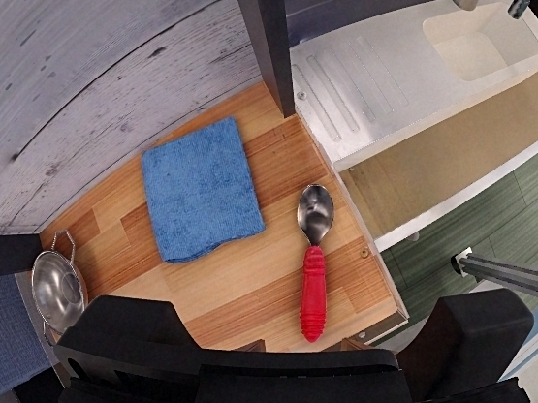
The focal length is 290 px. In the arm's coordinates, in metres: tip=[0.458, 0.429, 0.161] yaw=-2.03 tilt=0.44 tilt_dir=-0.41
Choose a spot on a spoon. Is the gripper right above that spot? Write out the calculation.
Spoon: pixel (316, 209)
Where the gripper would land: (304, 304)
Gap right in the image ≈ 0.011 m
Gap up in the image ≈ 0.078 m
Image right, in the arm's axes = (cos(yaw), sin(yaw)) = (cos(-2.03), sin(-2.03)) = (-0.443, -0.896)
Image up, in the arm's axes = (-sin(yaw), cos(yaw)) = (0.896, -0.443)
Move = gap right × image right + gap up × image up = 0.011 × (-0.443, -0.896) + 0.078 × (0.896, -0.443) = (0.065, -0.044) m
Target = tip + move = (0.458, 0.429) + (0.065, -0.044) = (0.523, 0.385) m
Length of the move = √(0.065² + (-0.044)²) = 0.078 m
Lined up (within 0.02 m)? 0.078 ≥ 0.02, so no
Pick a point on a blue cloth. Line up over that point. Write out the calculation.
Blue cloth: pixel (198, 167)
Where the gripper would land: (304, 304)
Gap right in the image ≈ -0.092 m
Gap up in the image ≈ 0.118 m
Image right, in the arm's axes = (cos(yaw), sin(yaw)) = (cos(-2.03), sin(-2.03)) = (-0.443, -0.896)
Image up, in the arm's axes = (-sin(yaw), cos(yaw)) = (0.896, -0.443)
Move = gap right × image right + gap up × image up = -0.092 × (-0.443, -0.896) + 0.118 × (0.896, -0.443) = (0.146, 0.030) m
Target = tip + move = (0.458, 0.429) + (0.146, 0.030) = (0.604, 0.459) m
Length of the move = √(0.146² + 0.030²) = 0.149 m
Lined up to begin with (within 0.02 m)? 0.149 ≥ 0.02, so no
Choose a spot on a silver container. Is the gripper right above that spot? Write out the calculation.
Silver container: pixel (53, 282)
Where the gripper would land: (304, 304)
Gap right in the image ≈ -0.295 m
Gap up in the image ≈ -0.001 m
Image right, in the arm's axes = (cos(yaw), sin(yaw)) = (cos(-2.03), sin(-2.03)) = (-0.443, -0.896)
Image up, in the arm's axes = (-sin(yaw), cos(yaw)) = (0.896, -0.443)
Move = gap right × image right + gap up × image up = -0.295 × (-0.443, -0.896) + (-0.001) × (0.896, -0.443) = (0.130, 0.265) m
Target = tip + move = (0.458, 0.429) + (0.130, 0.265) = (0.588, 0.694) m
Length of the move = √(0.130² + 0.265²) = 0.295 m
Lined up (within 0.02 m)? 0.295 ≥ 0.02, so no
